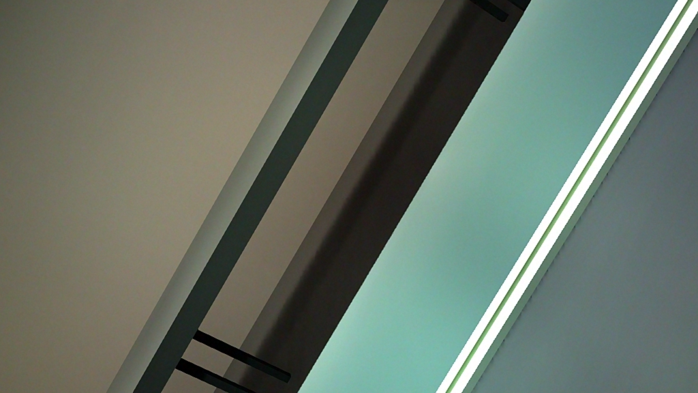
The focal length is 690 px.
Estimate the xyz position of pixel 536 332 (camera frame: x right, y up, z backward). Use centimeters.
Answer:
(14.9, -10.9, -55.0)

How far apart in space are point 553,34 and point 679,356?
0.489m

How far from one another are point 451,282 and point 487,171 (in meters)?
0.141

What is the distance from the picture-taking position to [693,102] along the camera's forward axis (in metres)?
0.518

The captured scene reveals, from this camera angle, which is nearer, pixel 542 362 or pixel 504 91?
pixel 542 362

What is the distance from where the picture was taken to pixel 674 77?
1.822 ft

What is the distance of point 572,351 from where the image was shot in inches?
19.65

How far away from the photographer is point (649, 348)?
434mm

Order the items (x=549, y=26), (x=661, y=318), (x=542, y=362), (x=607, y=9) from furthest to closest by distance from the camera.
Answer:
1. (x=549, y=26)
2. (x=607, y=9)
3. (x=542, y=362)
4. (x=661, y=318)

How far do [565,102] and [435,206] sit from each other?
231 millimetres

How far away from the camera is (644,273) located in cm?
47.3

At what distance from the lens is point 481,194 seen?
76.1 centimetres

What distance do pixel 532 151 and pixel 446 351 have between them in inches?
8.71

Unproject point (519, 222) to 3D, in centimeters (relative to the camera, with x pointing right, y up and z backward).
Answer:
(16.2, -2.5, -65.4)

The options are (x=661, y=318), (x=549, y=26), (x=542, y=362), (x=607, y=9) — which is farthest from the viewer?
(x=549, y=26)

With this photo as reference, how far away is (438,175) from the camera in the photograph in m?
0.910

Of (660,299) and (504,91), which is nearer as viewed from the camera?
(660,299)

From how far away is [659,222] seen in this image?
0.485m

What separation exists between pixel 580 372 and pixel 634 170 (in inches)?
6.62

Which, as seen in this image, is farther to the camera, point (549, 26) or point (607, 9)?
point (549, 26)

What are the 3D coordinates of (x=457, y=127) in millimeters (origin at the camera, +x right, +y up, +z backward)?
(148, 94, -937)

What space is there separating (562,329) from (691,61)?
0.777 feet

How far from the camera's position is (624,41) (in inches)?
25.53
